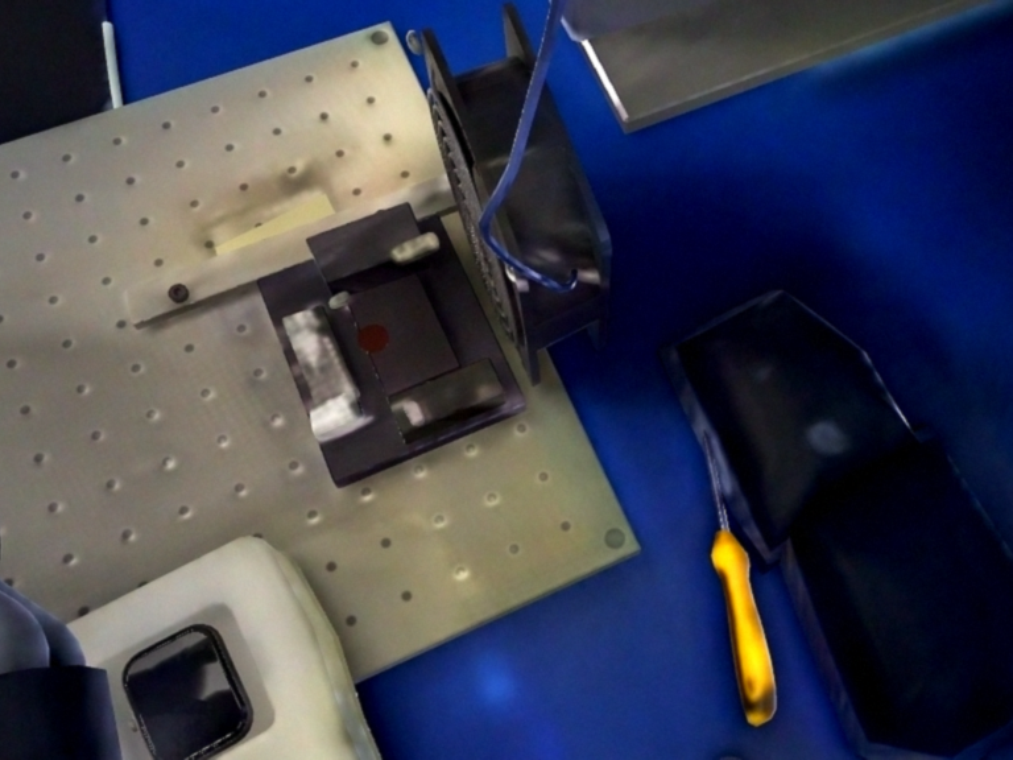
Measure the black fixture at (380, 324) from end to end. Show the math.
Real span ≈ 11.6 cm
Edges: (339, 225), (433, 449)
Span in pixels = sqrt((433 - 339)^2 + (449 - 225)^2) = 243 px
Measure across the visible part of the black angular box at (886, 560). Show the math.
Real span ≈ 22.8 cm
Edges: (751, 299), (986, 754)
Span in pixels = sqrt((986 - 751)^2 + (754 - 299)^2) = 512 px
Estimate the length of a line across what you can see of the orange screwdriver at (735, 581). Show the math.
Real span ≈ 13.5 cm
Edges: (704, 430), (764, 722)
Span in pixels = sqrt((764 - 704)^2 + (722 - 430)^2) = 298 px
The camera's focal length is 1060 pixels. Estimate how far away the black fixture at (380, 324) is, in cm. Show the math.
Depth = focal length * real span / span in pixels = 1060 * 11.6 / 243 = 50.6 cm
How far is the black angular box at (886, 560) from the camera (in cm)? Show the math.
Depth = focal length * real span / span in pixels = 1060 * 22.8 / 512 = 47.2 cm
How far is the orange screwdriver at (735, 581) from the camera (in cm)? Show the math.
Depth = focal length * real span / span in pixels = 1060 * 13.5 / 298 = 48.0 cm
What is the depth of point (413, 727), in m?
0.455
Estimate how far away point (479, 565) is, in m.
0.474
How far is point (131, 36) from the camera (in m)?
0.588
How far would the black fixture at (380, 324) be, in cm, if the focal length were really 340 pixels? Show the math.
Depth = focal length * real span / span in pixels = 340 * 11.6 / 243 = 16.2 cm
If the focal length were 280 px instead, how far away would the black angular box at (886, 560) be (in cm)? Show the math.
Depth = focal length * real span / span in pixels = 280 * 22.8 / 512 = 12.5 cm
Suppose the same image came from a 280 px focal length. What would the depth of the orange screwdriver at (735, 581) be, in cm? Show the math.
Depth = focal length * real span / span in pixels = 280 * 13.5 / 298 = 12.7 cm
